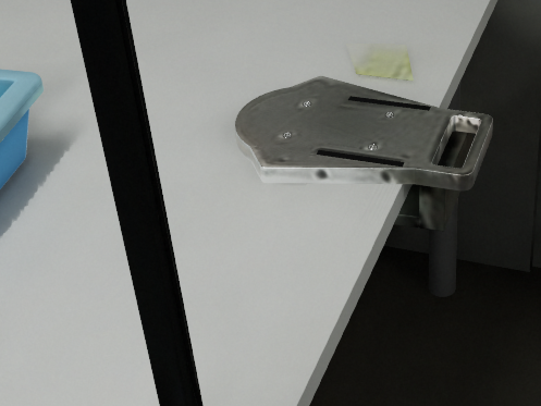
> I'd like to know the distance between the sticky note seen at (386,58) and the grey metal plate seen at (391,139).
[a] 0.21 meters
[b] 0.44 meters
a
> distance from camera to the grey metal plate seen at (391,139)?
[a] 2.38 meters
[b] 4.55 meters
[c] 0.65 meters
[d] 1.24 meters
d
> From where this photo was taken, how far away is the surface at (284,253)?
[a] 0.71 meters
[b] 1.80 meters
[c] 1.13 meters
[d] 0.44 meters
c
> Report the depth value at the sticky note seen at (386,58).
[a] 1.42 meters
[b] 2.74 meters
a
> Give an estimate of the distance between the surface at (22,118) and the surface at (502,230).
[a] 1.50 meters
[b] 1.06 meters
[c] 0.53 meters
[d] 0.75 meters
b
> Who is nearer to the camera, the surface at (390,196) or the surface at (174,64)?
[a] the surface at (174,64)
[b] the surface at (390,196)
b
